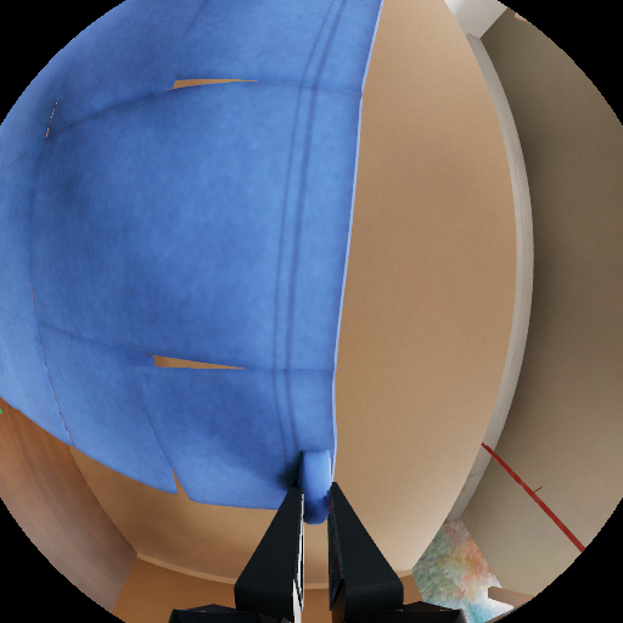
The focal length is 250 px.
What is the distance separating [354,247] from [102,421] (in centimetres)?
25.5

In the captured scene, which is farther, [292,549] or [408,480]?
[408,480]

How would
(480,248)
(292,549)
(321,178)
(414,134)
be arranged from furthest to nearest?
(480,248), (414,134), (321,178), (292,549)

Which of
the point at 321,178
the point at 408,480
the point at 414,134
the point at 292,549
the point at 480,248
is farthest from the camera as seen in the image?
the point at 408,480

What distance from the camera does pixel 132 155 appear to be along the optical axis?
0.174ft

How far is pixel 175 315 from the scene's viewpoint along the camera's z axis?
0.067 m

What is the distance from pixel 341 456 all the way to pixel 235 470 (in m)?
0.257

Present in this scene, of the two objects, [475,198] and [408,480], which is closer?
[475,198]

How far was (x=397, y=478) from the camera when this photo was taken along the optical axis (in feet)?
1.013

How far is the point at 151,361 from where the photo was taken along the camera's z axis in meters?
0.073

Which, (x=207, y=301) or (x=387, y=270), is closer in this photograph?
(x=207, y=301)

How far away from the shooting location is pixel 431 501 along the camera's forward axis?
327mm

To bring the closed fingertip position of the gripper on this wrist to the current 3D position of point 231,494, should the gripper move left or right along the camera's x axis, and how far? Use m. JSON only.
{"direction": "left", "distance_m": 0.038}

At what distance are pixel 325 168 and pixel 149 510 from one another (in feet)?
1.984

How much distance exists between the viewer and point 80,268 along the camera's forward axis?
2.42 inches

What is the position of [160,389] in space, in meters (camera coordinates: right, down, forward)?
(-0.052, 0.027, 0.072)

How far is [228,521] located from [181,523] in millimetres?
117

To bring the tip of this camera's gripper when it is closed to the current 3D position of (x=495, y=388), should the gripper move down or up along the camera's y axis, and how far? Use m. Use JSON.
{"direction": "down", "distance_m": 0.043}

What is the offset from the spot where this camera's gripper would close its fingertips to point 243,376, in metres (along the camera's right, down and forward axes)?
(-0.022, -0.053, -0.013)

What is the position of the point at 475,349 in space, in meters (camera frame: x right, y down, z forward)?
(0.217, 0.051, 0.280)

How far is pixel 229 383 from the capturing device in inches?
2.90

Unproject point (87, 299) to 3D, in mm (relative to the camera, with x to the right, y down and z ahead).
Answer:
(-81, -4, 64)

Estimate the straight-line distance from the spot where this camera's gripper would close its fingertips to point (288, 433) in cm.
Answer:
3.3

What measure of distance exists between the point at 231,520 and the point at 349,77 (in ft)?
1.747

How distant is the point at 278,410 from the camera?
0.253ft

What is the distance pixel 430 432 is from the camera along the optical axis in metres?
0.297

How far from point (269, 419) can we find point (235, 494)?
0.056 metres
